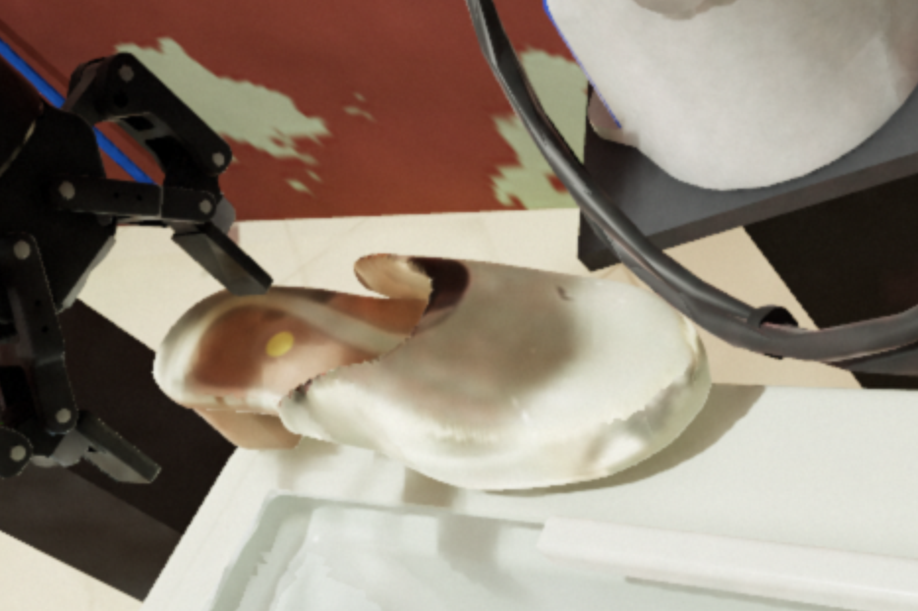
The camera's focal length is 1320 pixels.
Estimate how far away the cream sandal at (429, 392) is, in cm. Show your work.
Actual span ≈ 8.8 cm
Opposite edges: (417, 471), (450, 257)
Span in the image = √((450 - 417)² + (471 - 257)²) = 217 px
Depth = focal length × actual span / span in the image = 1320 × 8.8 / 217 = 53.5 cm
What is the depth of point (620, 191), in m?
0.583
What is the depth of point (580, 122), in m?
1.846
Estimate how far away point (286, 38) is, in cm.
189.1
